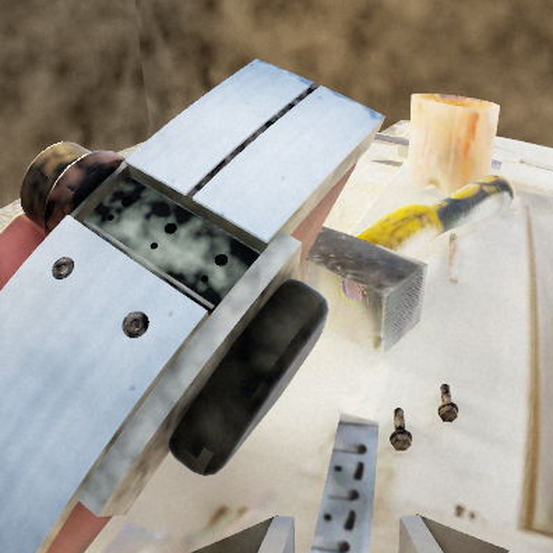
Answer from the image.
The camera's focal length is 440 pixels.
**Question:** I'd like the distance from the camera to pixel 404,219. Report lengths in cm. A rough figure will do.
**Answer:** Its depth is about 30 centimetres.

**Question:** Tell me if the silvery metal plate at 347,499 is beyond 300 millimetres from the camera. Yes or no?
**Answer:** No.

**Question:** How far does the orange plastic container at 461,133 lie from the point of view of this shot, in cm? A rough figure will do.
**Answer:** Roughly 39 centimetres.

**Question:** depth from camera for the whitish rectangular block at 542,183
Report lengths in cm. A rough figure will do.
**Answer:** Maybe 45 centimetres.

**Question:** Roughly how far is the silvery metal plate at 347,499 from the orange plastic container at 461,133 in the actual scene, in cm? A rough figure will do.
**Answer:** I get 36 centimetres.

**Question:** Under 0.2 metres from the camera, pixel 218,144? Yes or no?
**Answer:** Yes.

